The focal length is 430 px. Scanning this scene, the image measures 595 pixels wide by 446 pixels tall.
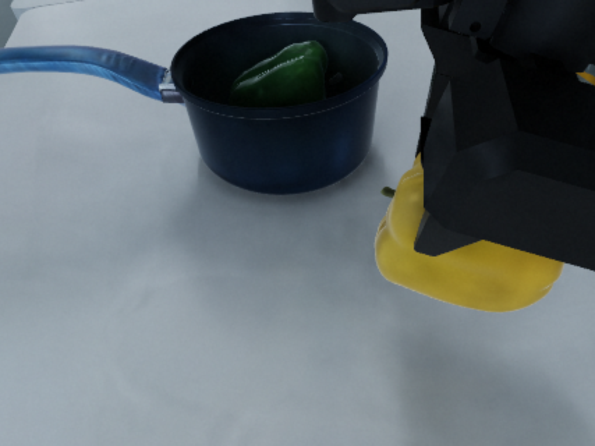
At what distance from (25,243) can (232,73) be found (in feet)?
0.768

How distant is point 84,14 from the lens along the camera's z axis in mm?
679

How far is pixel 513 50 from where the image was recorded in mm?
137

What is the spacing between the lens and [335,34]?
39.8 centimetres

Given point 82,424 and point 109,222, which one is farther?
point 109,222

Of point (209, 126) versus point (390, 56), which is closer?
point (209, 126)

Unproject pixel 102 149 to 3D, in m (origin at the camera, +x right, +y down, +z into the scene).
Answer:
(-0.187, -0.070, 0.414)

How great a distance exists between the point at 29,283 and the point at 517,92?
1.053ft

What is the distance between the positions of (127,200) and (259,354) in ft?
0.610

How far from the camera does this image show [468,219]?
0.338ft

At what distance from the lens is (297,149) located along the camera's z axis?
1.032 feet

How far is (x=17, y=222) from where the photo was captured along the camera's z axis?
34.9cm

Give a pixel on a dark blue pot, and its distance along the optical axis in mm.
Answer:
[300,138], 308 mm

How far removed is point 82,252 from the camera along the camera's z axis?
321 millimetres

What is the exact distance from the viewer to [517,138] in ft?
0.297

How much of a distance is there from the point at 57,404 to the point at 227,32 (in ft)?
1.065

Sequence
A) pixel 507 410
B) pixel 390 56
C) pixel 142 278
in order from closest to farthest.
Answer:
pixel 507 410 < pixel 142 278 < pixel 390 56

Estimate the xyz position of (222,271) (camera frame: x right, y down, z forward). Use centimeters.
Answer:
(-5.2, 3.4, 30.2)
